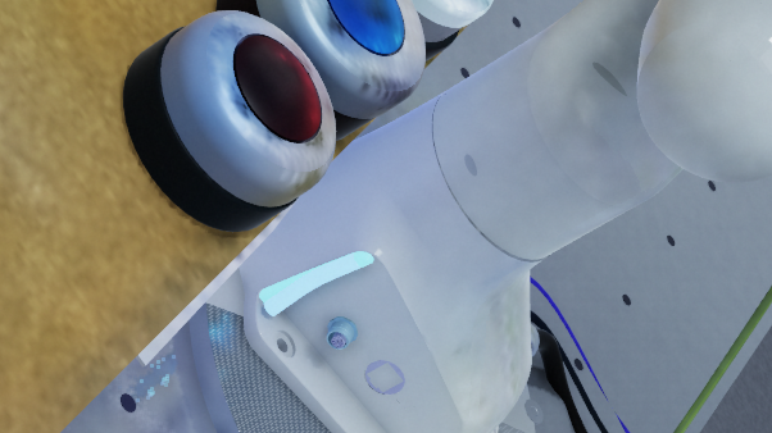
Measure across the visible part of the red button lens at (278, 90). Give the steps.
True size ~ 3.9 cm
Edge pixels: (244, 39), (310, 138)
Apparent size = sqrt((310 - 244)**2 + (138 - 39)**2) = 119 px
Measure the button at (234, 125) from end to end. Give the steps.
True size ~ 7.0 cm
Edge pixels: (171, 30), (288, 205)
Apparent size = sqrt((288 - 171)**2 + (205 - 30)**2) = 211 px
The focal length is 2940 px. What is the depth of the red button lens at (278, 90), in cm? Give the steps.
Distance from the camera = focal length * true size / apparent size = 2940 * 3.9 / 119 = 96.4 cm
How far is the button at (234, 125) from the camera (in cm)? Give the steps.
Distance from the camera = focal length * true size / apparent size = 2940 * 7.0 / 211 = 97.5 cm
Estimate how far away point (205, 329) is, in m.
1.62
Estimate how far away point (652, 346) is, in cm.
199.5
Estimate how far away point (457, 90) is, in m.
1.63
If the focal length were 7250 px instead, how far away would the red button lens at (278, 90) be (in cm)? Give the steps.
Distance from the camera = focal length * true size / apparent size = 7250 * 3.9 / 119 = 237.6 cm
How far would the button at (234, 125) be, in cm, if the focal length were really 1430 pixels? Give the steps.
Distance from the camera = focal length * true size / apparent size = 1430 * 7.0 / 211 = 47.4 cm
